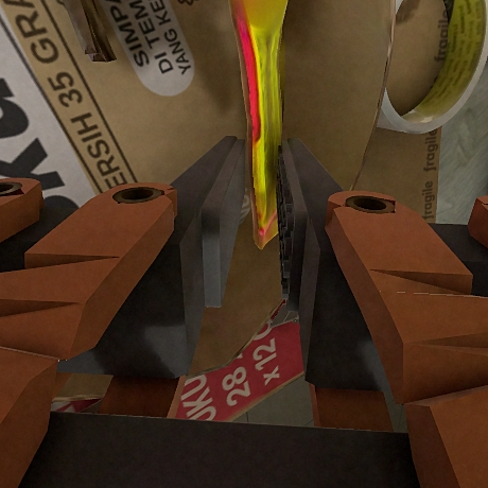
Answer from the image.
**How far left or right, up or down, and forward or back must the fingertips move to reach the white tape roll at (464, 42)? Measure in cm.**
12.6cm right, 5.0cm up, 12.3cm forward

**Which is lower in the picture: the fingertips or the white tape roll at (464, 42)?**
the fingertips

